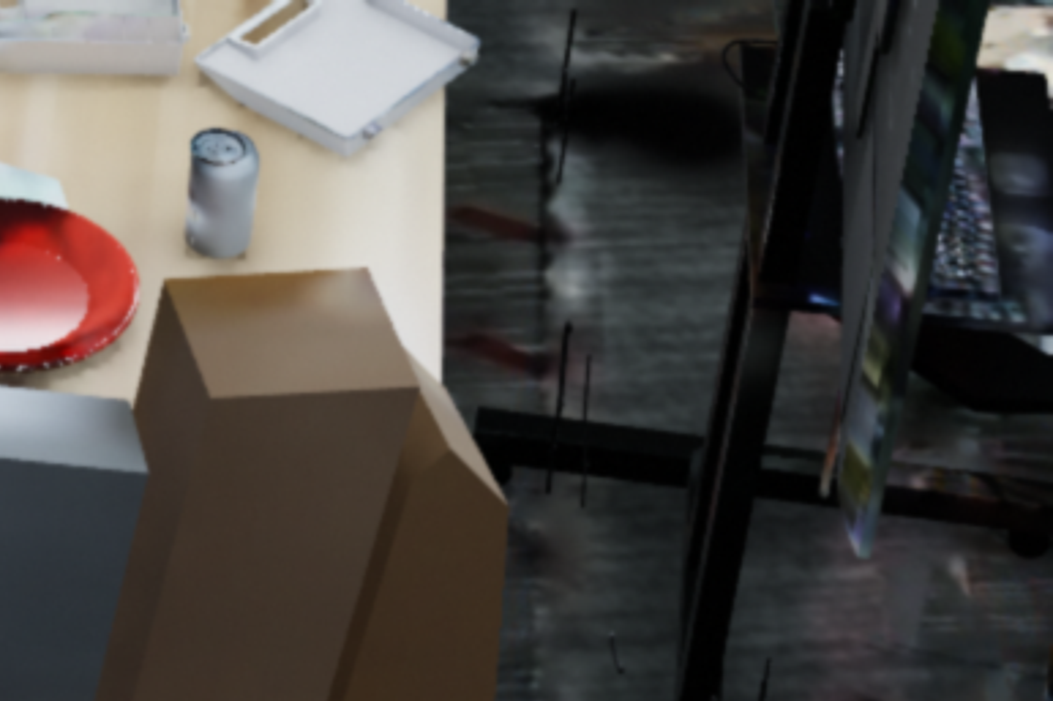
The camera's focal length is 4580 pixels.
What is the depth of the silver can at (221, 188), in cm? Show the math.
Actual size ≈ 12.4 cm
Edges: (216, 258), (227, 131)
Size in the image = √((227 − 216)² + (258 − 131)²) = 127 px
Depth = focal length × actual size ÷ size in the image = 4580 × 12.4 ÷ 127 = 447.2 cm
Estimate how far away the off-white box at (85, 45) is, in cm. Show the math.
Actual size ≈ 6.3 cm
Edges: (85, 10), (85, 73)
Size in the image = 73 − 10 = 63 px
Depth = focal length × actual size ÷ size in the image = 4580 × 6.3 ÷ 63 = 458.0 cm
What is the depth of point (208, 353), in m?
3.62
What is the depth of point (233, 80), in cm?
457.8
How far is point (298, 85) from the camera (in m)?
4.62
